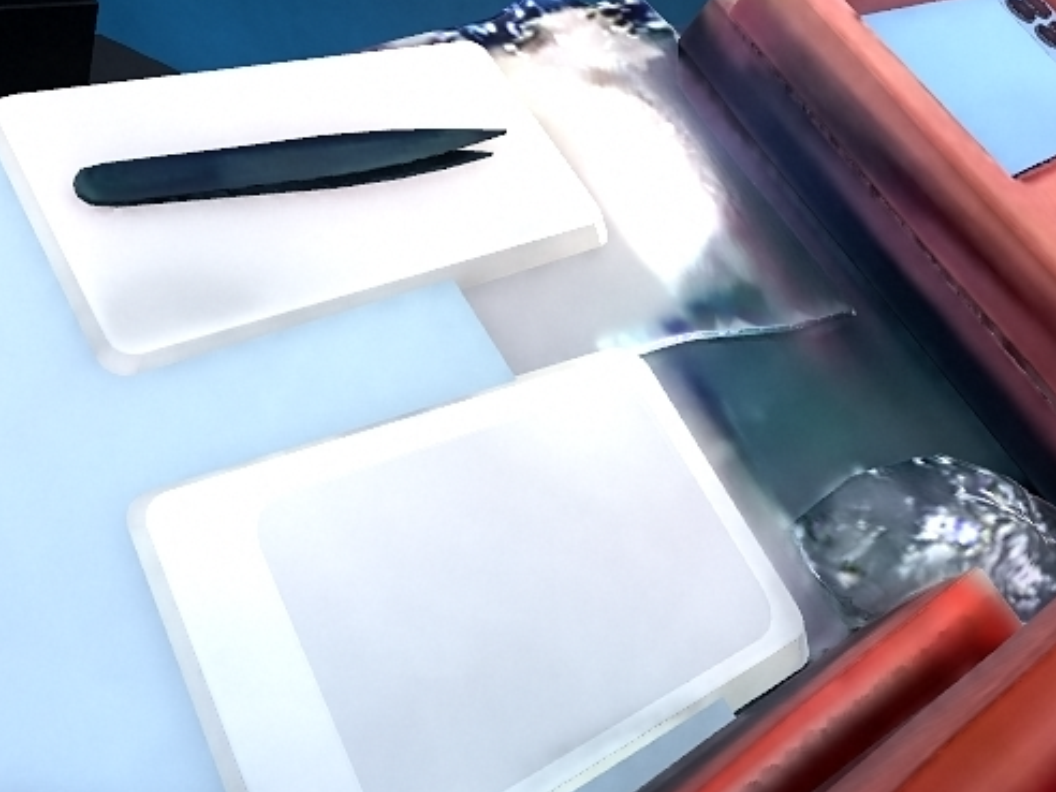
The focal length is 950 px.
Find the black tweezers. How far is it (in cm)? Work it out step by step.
Pixel: (383, 164)
Edge pixels: (73, 187), (458, 148)
Span in pixels = sqrt((458 - 73)**2 + (187 - 148)**2) = 387 px
True span ~ 10.2 cm
Depth = focal length * true span / span in pixels = 950 * 10.2 / 387 = 25.0 cm
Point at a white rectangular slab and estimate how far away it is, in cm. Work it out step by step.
Pixel: (443, 636)
Edge pixels: (418, 449), (591, 740)
Span in pixels = sqrt((591 - 418)**2 + (740 - 449)**2) = 339 px
True span ~ 7.0 cm
Depth = focal length * true span / span in pixels = 950 * 7.0 / 339 = 19.6 cm
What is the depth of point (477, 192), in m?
0.274
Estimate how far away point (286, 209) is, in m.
0.244
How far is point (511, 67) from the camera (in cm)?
32.5
